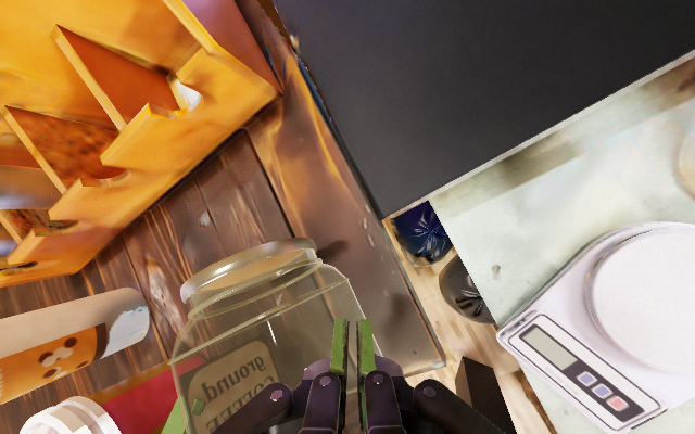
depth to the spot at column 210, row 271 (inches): 5.9
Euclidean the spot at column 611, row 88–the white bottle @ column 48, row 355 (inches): 21.9
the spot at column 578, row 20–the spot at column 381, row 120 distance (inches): 6.3
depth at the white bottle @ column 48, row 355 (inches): 9.9
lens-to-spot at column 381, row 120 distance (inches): 9.3
